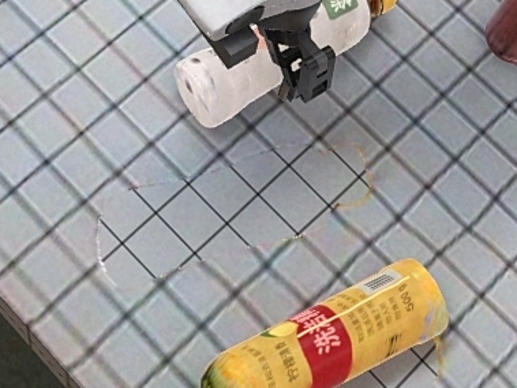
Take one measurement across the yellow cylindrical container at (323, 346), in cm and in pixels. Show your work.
True span ≈ 6.3 cm
Edge pixels: (305, 310), (342, 383)
Span in the image = sqrt((342 - 305)^2 + (383 - 310)^2) = 82 px
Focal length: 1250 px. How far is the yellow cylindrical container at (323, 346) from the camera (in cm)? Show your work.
Distance = focal length * true span / span in the image = 1250 * 6.3 / 82 = 96.0 cm
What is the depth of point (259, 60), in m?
1.06
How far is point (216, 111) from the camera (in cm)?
104.7
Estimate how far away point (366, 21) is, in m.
1.10
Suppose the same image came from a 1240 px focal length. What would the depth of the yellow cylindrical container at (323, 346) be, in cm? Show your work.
Distance = focal length * true span / span in the image = 1240 * 6.3 / 82 = 95.3 cm
